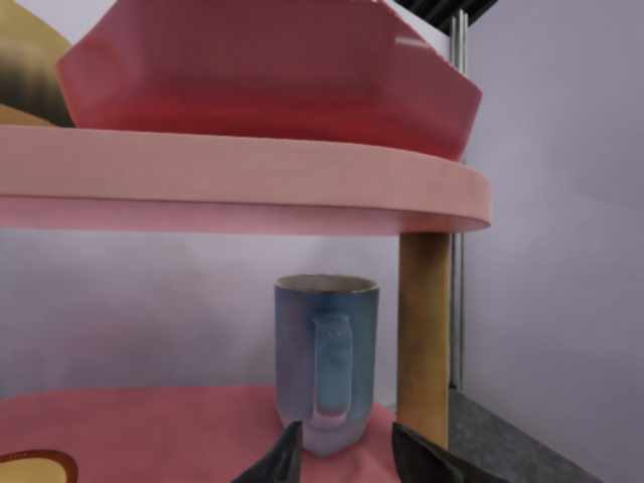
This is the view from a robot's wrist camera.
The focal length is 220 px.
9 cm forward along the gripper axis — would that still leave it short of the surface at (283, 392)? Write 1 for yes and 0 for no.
0

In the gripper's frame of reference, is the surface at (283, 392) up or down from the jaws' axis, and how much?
4.3 cm down

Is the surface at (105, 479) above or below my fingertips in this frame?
below

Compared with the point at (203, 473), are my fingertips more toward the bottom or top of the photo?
top

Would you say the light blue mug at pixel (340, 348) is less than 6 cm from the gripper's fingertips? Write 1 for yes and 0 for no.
1

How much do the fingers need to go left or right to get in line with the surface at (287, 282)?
4.1 cm left

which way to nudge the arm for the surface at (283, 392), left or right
left

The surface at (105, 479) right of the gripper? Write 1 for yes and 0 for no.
0

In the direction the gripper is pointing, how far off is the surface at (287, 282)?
11.0 cm

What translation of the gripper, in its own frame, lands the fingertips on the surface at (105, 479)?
13.9 cm left, 7.4 cm down and 2.1 cm forward

